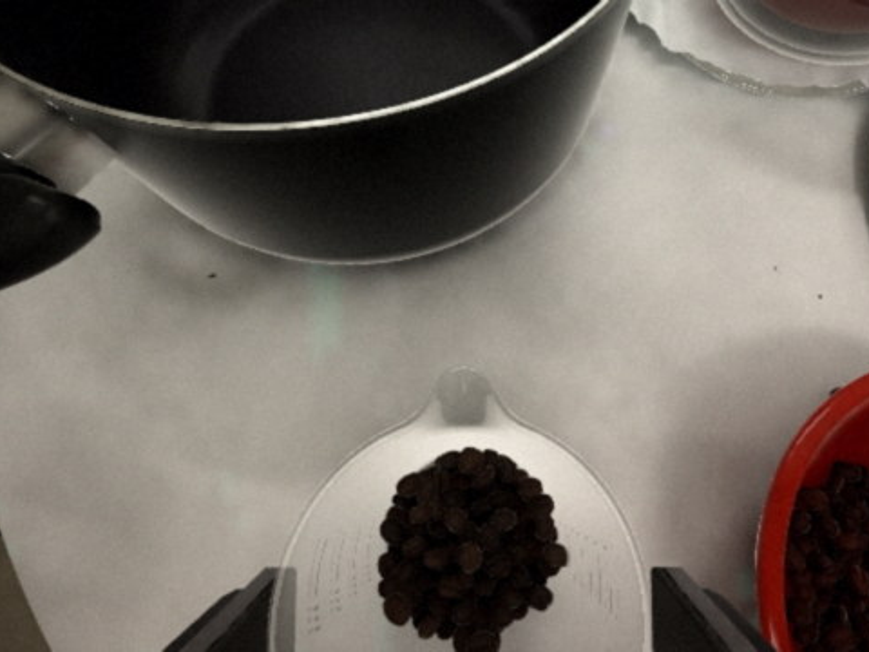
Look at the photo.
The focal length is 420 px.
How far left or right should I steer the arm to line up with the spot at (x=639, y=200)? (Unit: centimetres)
8.3 cm to the right.
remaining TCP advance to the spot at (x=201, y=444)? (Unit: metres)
0.066 m forward.
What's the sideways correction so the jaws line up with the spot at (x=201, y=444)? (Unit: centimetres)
About 11.9 cm to the left.
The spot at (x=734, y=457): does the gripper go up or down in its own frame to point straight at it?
Shift up.
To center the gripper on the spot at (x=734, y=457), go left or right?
I'm going with right.
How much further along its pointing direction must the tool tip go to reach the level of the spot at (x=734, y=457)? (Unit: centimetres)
Around 6.8 cm forward.
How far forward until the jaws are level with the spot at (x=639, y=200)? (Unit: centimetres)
9.8 cm more.
